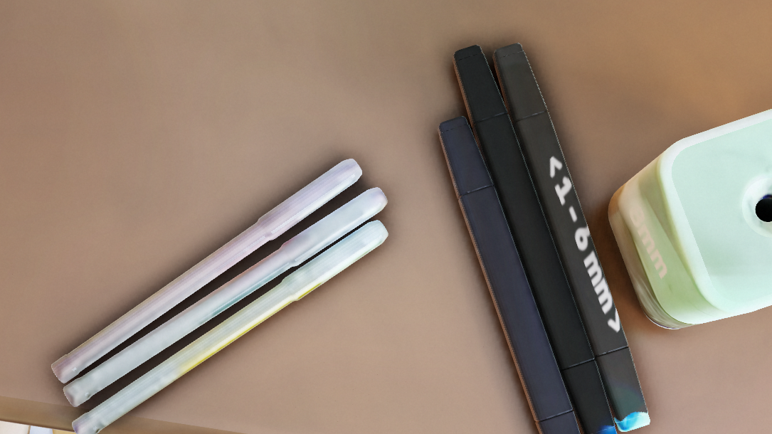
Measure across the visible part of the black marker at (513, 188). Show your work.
Actual size ≈ 11.4 cm
Edge pixels: (464, 48), (560, 319)
Size in pixels = √((560 - 464)² + (319 - 48)²) = 288 px
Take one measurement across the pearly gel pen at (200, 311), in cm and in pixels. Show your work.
Actual size ≈ 14.7 cm
Edge pixels: (67, 398), (384, 193)
Size in pixels = √((384 - 67)² + (398 - 193)²) = 378 px
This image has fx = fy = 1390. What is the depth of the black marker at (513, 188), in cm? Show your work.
Depth = focal length × actual size / size in pixels = 1390 × 11.4 / 288 = 55.0 cm
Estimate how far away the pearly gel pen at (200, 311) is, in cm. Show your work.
Depth = focal length × actual size / size in pixels = 1390 × 14.7 / 378 = 54.1 cm
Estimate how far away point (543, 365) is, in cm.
53.6
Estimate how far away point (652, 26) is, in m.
0.573
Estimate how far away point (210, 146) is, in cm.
56.9
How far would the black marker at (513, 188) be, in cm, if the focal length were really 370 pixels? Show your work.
Depth = focal length × actual size / size in pixels = 370 × 11.4 / 288 = 14.6 cm
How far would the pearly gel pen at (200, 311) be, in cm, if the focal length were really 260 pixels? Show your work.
Depth = focal length × actual size / size in pixels = 260 × 14.7 / 378 = 10.1 cm
